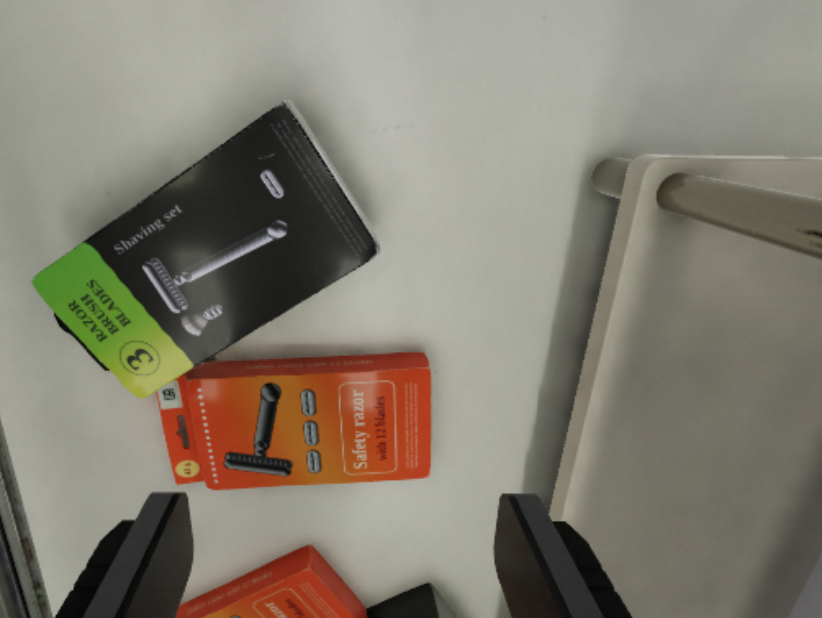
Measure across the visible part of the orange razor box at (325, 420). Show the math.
True span: about 20.0 cm
Edge pixels: (163, 428), (430, 415)
Apparent span = sqrt((430 - 163)^2 + (428 - 415)^2) = 267 px
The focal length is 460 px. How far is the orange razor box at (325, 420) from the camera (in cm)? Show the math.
Depth = focal length * true span / apparent span = 460 * 20.0 / 267 = 34.5 cm
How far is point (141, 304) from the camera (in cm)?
27.2
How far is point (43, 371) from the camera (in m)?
0.349
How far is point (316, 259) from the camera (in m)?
0.264
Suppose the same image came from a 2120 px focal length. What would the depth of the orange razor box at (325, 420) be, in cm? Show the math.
Depth = focal length * true span / apparent span = 2120 * 20.0 / 267 = 158.8 cm
